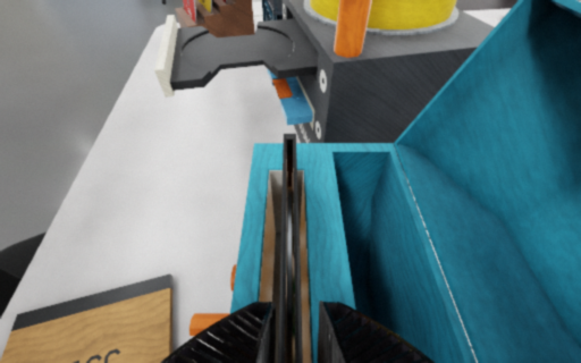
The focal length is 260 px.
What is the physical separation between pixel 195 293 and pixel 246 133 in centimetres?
24.1

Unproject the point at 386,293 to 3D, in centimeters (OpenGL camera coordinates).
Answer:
(7.6, -8.9, -20.5)

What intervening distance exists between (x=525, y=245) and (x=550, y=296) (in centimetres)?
3.1

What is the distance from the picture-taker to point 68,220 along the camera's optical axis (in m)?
0.302

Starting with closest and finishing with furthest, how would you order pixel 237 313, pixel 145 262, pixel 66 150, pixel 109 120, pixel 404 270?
pixel 237 313 < pixel 404 270 < pixel 145 262 < pixel 109 120 < pixel 66 150

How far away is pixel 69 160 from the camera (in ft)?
4.671

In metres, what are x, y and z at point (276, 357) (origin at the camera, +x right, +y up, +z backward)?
(-0.010, -0.128, -0.188)

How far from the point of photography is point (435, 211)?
0.164m

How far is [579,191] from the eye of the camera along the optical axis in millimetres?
148

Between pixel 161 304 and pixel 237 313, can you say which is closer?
pixel 237 313

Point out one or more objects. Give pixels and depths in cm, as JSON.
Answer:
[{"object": "caddy", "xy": [297, 107], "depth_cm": 30.6}]

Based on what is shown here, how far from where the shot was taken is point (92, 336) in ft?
0.717

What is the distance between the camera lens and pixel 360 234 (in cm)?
24.7

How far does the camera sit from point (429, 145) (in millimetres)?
197

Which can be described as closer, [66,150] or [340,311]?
[340,311]

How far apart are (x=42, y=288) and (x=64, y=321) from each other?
2.12 inches

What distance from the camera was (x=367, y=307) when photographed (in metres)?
0.235

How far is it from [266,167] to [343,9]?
0.130 metres
